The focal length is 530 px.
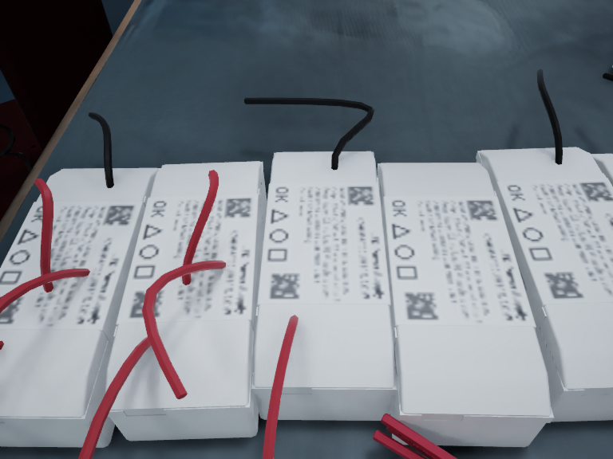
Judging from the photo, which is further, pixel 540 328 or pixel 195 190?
pixel 195 190

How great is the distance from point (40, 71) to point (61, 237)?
578 mm

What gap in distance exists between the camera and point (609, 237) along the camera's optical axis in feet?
0.497

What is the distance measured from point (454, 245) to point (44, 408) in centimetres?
11.4

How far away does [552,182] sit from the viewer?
0.548ft

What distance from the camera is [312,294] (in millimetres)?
141

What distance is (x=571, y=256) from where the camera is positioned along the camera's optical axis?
0.147 metres

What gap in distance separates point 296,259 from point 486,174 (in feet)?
0.229

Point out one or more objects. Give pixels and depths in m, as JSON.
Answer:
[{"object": "wired component", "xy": [206, 235], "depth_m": 0.157}]

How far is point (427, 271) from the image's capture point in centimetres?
14.5

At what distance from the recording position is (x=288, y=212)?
162mm

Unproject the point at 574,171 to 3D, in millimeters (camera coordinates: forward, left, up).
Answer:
(171, -86, 19)

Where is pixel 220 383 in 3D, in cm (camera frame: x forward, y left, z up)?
(12.8, 2.1, -3.7)

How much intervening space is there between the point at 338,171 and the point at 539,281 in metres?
0.069

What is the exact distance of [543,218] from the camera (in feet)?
0.515

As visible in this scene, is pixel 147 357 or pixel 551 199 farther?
pixel 551 199

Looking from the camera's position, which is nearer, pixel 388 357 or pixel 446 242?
pixel 388 357

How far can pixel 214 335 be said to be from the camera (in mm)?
134
